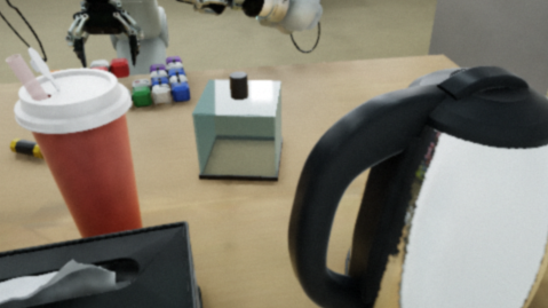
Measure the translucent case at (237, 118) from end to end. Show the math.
True size ≈ 14.0 cm
Edges: (237, 72), (237, 180)
Size in pixels = 180 - 72 = 108 px
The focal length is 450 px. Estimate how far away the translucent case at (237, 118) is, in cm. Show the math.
Distance from the camera = focal length × true size / size in pixels = 450 × 14.0 / 108 = 58.3 cm
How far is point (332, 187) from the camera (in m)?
0.28
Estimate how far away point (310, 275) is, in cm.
32.3
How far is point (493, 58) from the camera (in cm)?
134.6
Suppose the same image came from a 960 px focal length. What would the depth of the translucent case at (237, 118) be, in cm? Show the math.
Distance from the camera = focal length × true size / size in pixels = 960 × 14.0 / 108 = 124.4 cm
